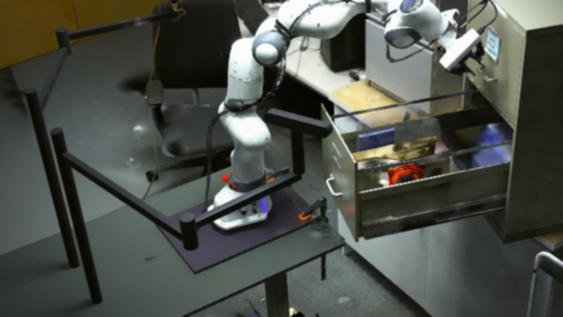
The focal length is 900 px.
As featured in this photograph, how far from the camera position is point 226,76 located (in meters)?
4.494

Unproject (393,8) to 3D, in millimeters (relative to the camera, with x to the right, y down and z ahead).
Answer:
(331, -443, 2651)

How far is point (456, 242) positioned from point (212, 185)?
37.34 inches

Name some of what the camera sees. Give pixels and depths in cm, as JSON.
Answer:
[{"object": "paper note", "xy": [494, 42], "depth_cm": 268.7}, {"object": "blue box", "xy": [369, 138], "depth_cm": 294.6}, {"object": "gold rectangular packet", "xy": [422, 146], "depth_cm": 295.2}]

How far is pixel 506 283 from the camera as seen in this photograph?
3.230 meters

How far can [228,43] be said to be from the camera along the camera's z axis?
4.386 meters

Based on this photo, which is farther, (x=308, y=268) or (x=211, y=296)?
(x=308, y=268)

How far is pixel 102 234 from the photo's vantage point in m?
3.088

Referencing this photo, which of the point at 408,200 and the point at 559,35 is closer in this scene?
the point at 559,35

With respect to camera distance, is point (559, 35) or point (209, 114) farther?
point (209, 114)

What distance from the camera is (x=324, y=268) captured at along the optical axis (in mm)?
3279

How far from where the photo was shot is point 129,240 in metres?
3.055

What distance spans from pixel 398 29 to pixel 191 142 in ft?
6.204

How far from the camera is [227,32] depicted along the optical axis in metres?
4.351

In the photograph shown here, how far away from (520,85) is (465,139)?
0.409 meters

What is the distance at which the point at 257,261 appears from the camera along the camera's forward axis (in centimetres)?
294.2

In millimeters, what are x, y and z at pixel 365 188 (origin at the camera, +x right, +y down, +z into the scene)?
(276, 100, 2948)

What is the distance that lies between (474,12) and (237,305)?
1834 mm
